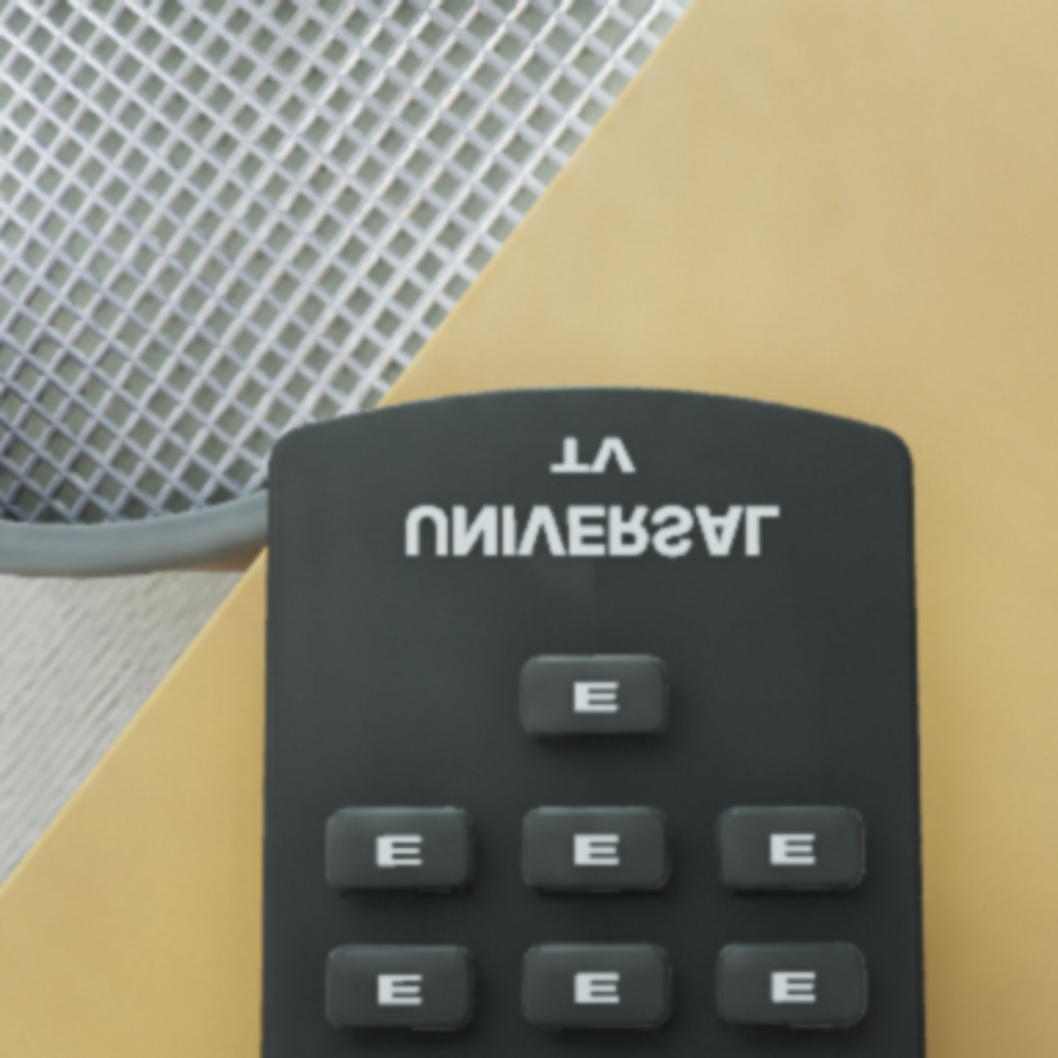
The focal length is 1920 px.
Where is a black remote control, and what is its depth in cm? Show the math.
Location: (700, 973)
Endpoints: (262, 856), (921, 856)
Size in the image = 921 − 262 = 659 px
Real size ≈ 4.8 cm
Distance from the camera = focal length × real size ÷ size in the image = 1920 × 4.8 ÷ 659 = 14.0 cm
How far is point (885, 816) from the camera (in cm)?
13.9
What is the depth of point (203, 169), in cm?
48.0
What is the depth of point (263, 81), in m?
0.476
